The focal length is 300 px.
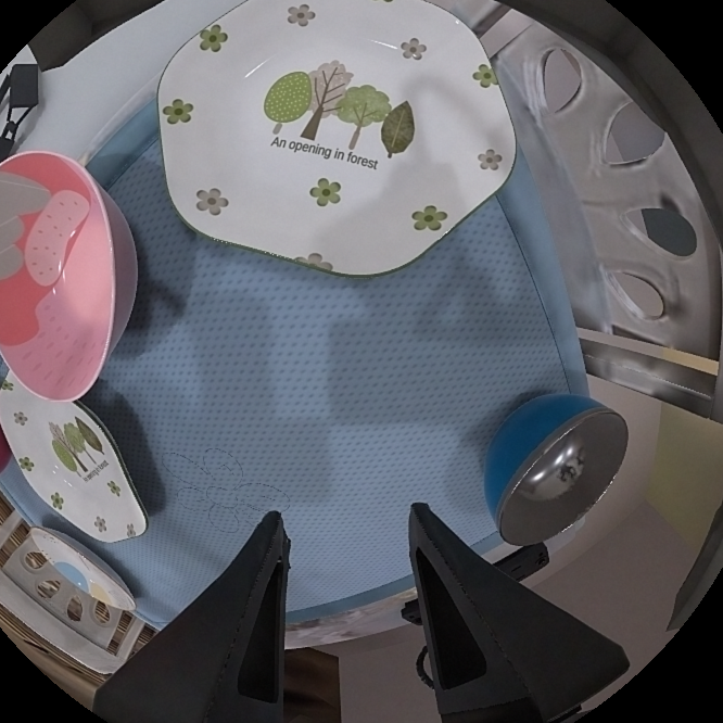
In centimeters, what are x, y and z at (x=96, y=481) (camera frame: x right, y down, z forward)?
(-25.0, 11.9, 19.3)

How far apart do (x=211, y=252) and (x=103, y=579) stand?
1.740 ft

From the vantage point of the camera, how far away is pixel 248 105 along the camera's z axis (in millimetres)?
120

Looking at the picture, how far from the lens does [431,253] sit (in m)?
0.166

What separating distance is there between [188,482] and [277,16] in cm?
33.5

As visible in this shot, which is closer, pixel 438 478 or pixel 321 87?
pixel 321 87

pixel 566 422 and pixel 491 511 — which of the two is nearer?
pixel 566 422

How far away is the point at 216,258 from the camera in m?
0.153

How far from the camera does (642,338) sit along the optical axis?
0.187 meters

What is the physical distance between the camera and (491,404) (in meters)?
0.204

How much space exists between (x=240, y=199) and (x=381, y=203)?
0.244ft

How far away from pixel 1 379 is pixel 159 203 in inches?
11.14

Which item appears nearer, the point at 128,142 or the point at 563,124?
the point at 128,142

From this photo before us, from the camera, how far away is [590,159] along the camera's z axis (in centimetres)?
14.1

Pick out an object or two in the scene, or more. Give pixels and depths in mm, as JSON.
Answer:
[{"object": "pink bowl", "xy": [66, 266], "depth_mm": 129}, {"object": "blue bowl", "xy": [534, 500], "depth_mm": 213}, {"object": "hexagonal white plate", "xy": [63, 442], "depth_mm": 176}, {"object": "chair", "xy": [136, 625], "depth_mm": 338}, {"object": "round white plate", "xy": [73, 554], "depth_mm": 240}]

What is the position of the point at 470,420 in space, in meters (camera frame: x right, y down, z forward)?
(0.079, 0.043, 0.207)

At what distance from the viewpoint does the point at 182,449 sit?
193mm

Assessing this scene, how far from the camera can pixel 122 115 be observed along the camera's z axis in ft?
0.359
